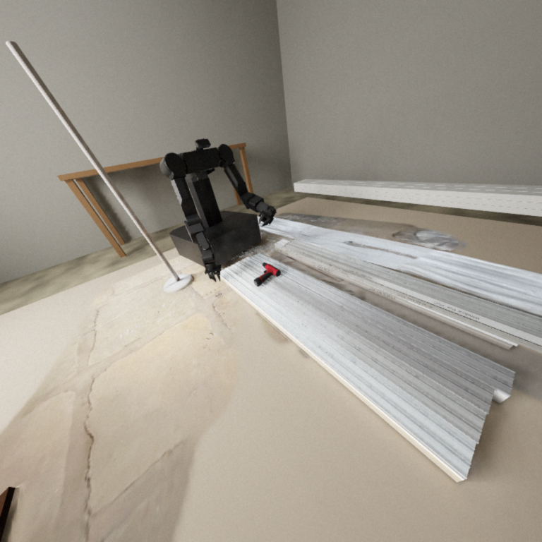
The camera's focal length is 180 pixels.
What's the distance from my viewpoint to the surface at (436,276)?
(1) 98.3 cm
(2) 28.0 cm
(3) 184.2 cm
(4) 52.4 cm
Answer: 1
distance camera the surface at (320,250)
(1) 244.7 cm
(2) 118.9 cm
Answer: 2
Let me check the distance from the surface at (320,250) to the surface at (436,276).
(1) 41.3 cm
(2) 27.1 cm
(3) 62.9 cm
Answer: 3
Say the depth of the surface at (157,154).
(1) 2129.4 cm
(2) 473.9 cm
(3) 223.5 cm
(4) 1004.5 cm
Answer: 3
Relative to the camera, is the surface at (380,281) nearer than the surface at (229,284)?
(1) Yes
(2) No
Answer: 1
How far from the camera would you say the surface at (531,322) is?
(1) 59.5 cm
(2) 99.4 cm
Answer: 1
Say the depth of the surface at (256,205).
(1) 311.9 cm
(2) 212.1 cm
(3) 144.3 cm
Answer: 3
